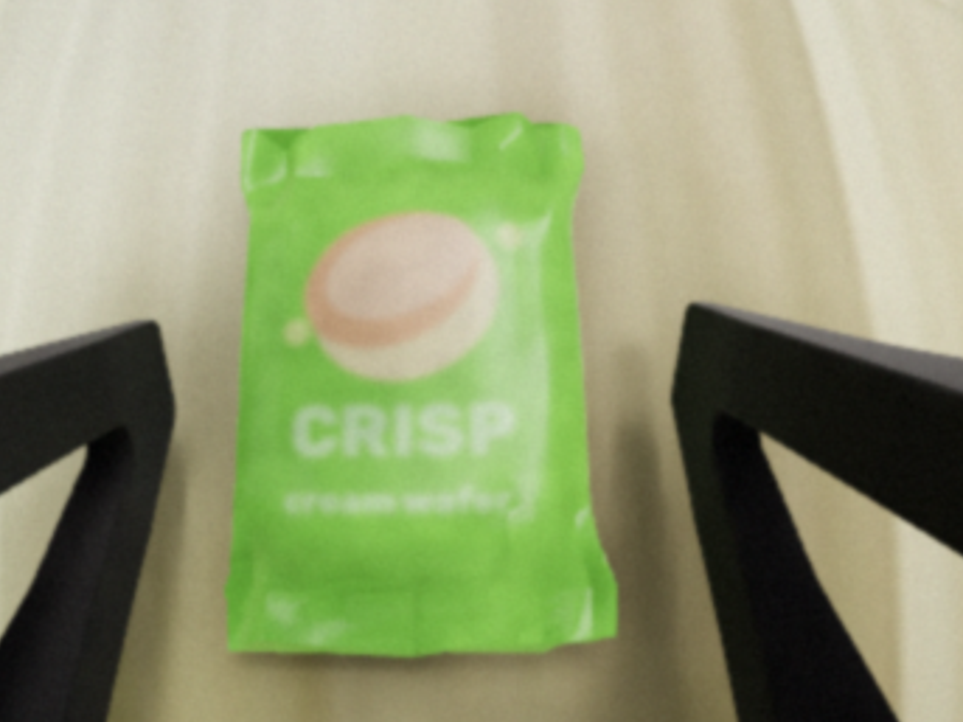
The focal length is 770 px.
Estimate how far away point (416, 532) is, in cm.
8.6
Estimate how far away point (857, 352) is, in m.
0.051
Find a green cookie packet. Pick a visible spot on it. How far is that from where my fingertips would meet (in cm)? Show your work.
Where the fingertips would meet: pixel (417, 363), depth: about 9.1 cm
Green cookie packet: pixel (450, 228), depth: about 9.9 cm
Ahead = object depth - fingertip depth = 9.9 - 9.1 = 0.8 cm
Right of the fingertips: about 0.4 cm
Down from the fingertips: about -1.6 cm
Total distance = sqrt(ahead^2 + right^2 + down^2) = sqrt(0.8^2 + 0.4^2 + (-1.6)^2) = 1.8 cm
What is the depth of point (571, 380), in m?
0.093
